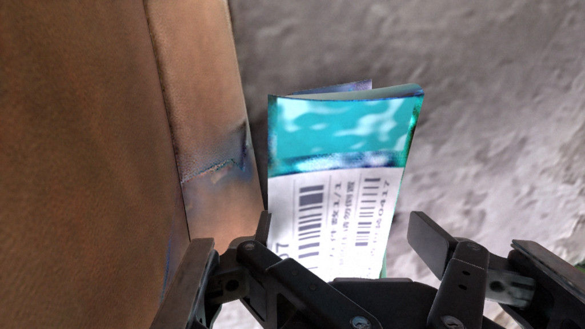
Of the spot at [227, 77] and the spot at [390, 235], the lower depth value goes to the spot at [227, 77].
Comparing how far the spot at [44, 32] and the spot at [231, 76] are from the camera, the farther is the spot at [231, 76].
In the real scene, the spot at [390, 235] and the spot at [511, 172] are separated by 16.2 centimeters, point to point.
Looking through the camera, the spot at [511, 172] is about 29.2 centimeters away.
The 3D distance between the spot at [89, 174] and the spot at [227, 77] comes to 13.6 centimeters.
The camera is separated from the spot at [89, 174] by 8.0 centimeters.
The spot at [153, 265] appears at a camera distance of 13.2 centimeters.
